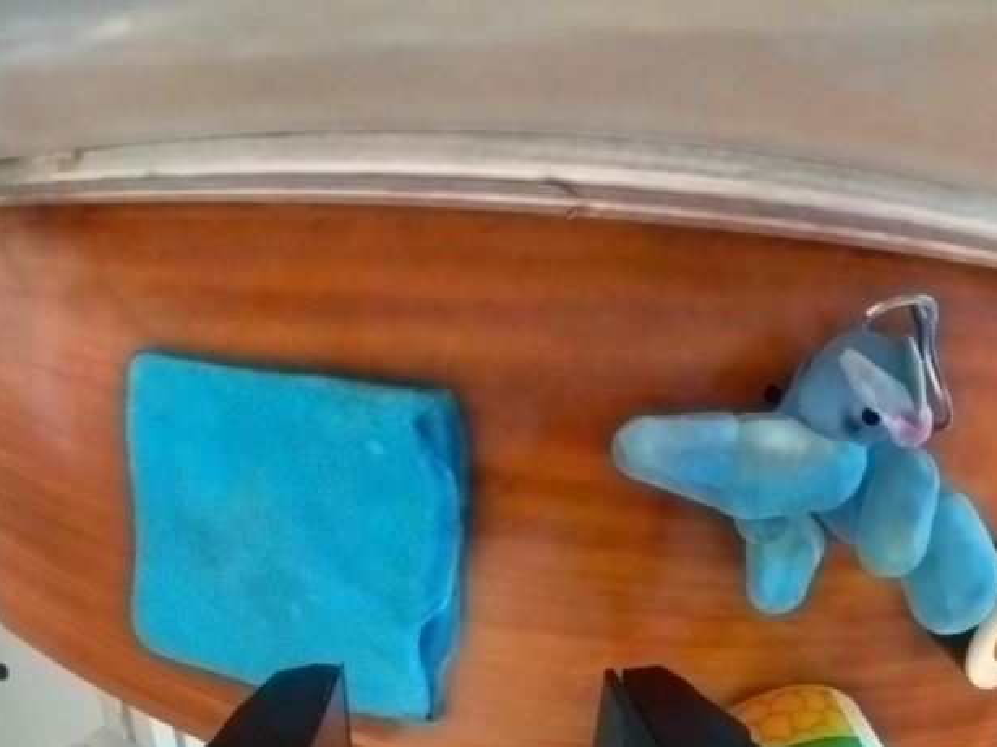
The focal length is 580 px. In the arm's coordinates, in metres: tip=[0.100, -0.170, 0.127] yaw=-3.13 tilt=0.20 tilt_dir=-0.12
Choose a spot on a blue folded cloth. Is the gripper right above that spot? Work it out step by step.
Blue folded cloth: at (269, 525)
Going straight down, the gripper lands at: (507, 606)
Error right in the image ≈ -0.068 m
Error up in the image ≈ 0.020 m
Image right, in the arm's axes = (cos(yaw), sin(yaw)) = (cos(-3.13), sin(-3.13)) = (-1.000, -0.012)
Image up, in the arm's axes = (-sin(yaw), cos(yaw)) = (0.012, -1.000)
Move = error right · image right + error up · image up = -0.068 · (-1.000, -0.012) + 0.020 · (0.012, -1.000) = (0.068, -0.019) m
Goal = tip + move = (0.100, -0.170) + (0.068, -0.019) = (0.168, -0.189) m
Length of the move = √(0.068² + (-0.019)²) = 0.071 m
Lined up (within 0.02 m)? 0.071 ≥ 0.02, so no
